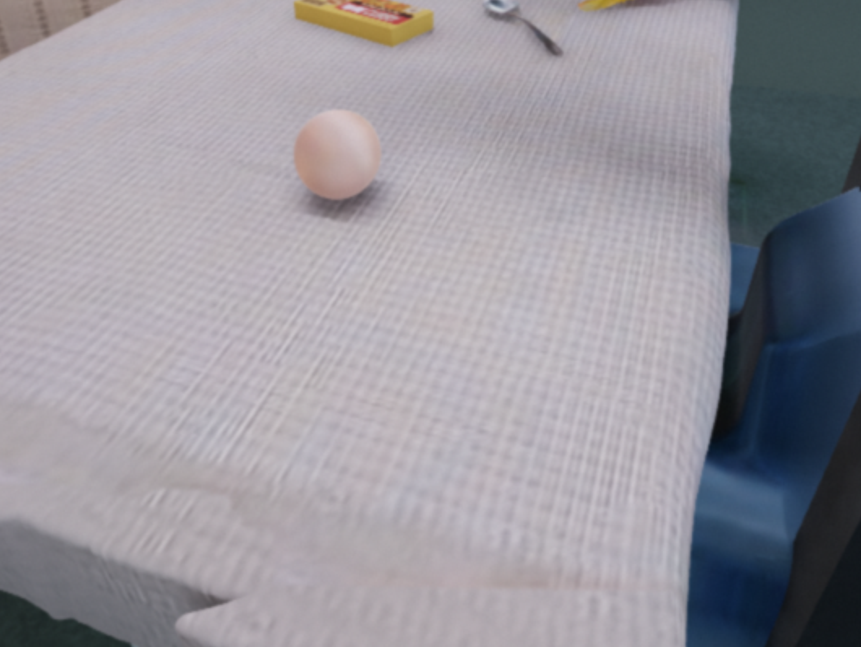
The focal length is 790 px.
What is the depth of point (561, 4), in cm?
91.8
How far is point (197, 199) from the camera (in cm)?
58.5
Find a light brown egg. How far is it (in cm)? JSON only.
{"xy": [320, 147], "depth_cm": 53.4}
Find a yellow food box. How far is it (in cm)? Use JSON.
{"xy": [390, 26], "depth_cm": 81.6}
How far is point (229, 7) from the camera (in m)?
0.95
